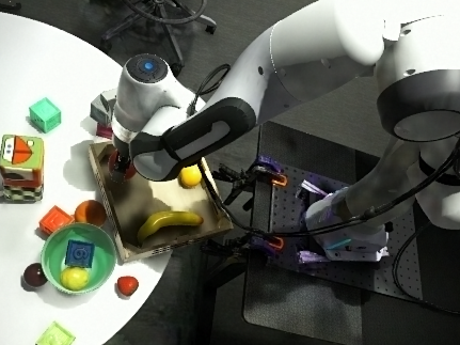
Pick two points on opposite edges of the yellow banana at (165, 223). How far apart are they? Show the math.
Real size ~ 15.0 cm
Opposite edges: (137, 235), (193, 212)
Size in pixels = sqrt((193 - 137)**2 + (235 - 212)**2) = 61 px
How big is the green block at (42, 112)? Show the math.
Real size ~ 7.5 cm
Opposite edges: (34, 104), (56, 126)
Size in pixels = sqrt((56 - 34)**2 + (126 - 104)**2) = 31 px
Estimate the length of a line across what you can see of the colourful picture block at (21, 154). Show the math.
Real size ~ 10.7 cm
Opposite edges: (20, 186), (23, 135)
Size in pixels = sqrt((23 - 20)**2 + (186 - 135)**2) = 51 px
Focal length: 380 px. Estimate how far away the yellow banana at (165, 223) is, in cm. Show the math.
Distance = focal length * real size / size in pixels = 380 * 15.0 / 61 = 93.4 cm
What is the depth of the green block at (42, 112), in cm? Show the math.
Distance = focal length * real size / size in pixels = 380 * 7.5 / 31 = 91.9 cm
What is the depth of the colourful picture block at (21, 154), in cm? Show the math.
Distance = focal length * real size / size in pixels = 380 * 10.7 / 51 = 79.7 cm
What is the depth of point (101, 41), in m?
2.031
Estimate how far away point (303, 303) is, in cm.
93.8
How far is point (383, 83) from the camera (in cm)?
44.3
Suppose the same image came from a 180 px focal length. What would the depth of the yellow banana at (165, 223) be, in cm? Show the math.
Distance = focal length * real size / size in pixels = 180 * 15.0 / 61 = 44.3 cm
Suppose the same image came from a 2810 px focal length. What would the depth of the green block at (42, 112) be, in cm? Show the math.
Distance = focal length * real size / size in pixels = 2810 * 7.5 / 31 = 679.8 cm
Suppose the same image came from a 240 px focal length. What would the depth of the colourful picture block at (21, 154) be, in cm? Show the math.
Distance = focal length * real size / size in pixels = 240 * 10.7 / 51 = 50.4 cm
